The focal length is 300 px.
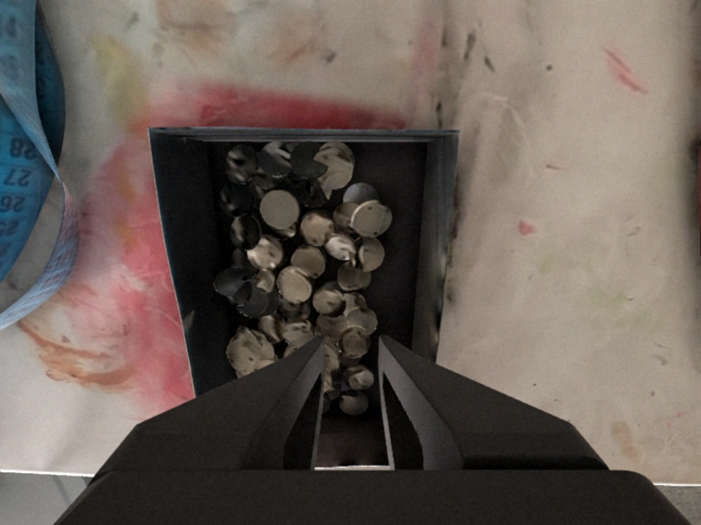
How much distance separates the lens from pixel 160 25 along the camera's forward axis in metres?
0.096

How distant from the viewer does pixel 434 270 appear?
0.316 ft

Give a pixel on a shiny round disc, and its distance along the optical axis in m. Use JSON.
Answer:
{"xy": [357, 336], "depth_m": 0.122}

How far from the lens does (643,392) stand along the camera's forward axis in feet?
0.457

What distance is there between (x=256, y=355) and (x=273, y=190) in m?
0.070

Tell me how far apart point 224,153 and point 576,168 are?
12.6cm

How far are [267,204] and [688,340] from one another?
185 millimetres

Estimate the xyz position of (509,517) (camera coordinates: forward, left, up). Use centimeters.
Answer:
(3.3, -1.7, -2.8)

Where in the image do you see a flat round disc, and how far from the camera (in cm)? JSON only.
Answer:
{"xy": [287, 211], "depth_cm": 10.5}

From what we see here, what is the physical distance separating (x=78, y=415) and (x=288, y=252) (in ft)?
0.450

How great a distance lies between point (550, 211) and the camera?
0.372 ft

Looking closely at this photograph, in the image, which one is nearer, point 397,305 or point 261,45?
point 261,45

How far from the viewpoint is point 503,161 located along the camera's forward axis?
10.8 cm

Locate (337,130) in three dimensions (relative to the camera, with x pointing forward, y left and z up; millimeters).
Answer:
(76, 3, 33)

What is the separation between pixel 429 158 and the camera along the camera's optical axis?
102mm

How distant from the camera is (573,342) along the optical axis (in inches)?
5.16

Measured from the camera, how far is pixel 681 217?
114mm

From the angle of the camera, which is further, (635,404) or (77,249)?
(635,404)

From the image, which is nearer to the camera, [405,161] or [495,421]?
[495,421]
